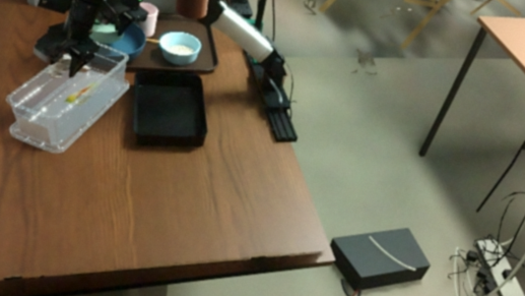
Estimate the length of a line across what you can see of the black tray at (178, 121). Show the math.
Actual span ~ 18.7 cm
Edges: (133, 108), (204, 110)
Span in pixels = sqrt((204 - 133)**2 + (110 - 108)**2) = 71 px
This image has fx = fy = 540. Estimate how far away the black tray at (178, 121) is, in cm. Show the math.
Distance = focal length * actual span / span in pixels = 540 * 18.7 / 71 = 142.2 cm
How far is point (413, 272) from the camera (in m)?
2.153
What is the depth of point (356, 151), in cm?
271.7
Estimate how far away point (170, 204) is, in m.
1.258
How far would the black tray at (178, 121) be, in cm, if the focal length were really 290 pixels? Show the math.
Distance = focal length * actual span / span in pixels = 290 * 18.7 / 71 = 76.4 cm
